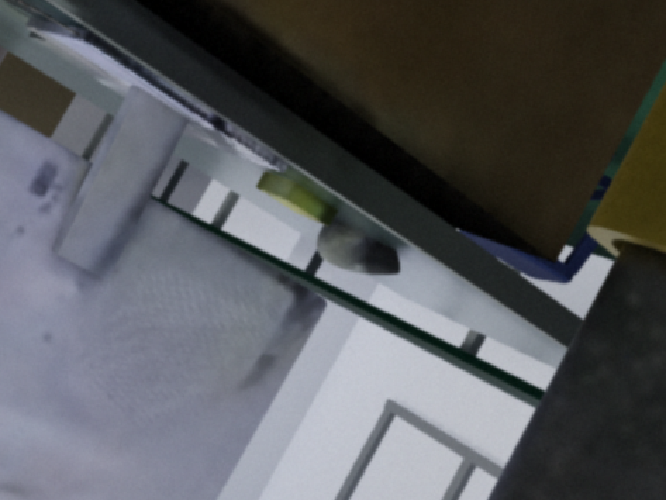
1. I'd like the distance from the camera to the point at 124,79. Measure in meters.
0.91 m
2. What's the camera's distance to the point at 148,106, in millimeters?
909 mm
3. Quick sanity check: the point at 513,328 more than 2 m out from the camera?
no
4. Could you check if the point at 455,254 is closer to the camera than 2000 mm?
yes
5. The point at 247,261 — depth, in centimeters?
107 cm
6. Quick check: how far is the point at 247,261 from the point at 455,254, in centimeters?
22 cm
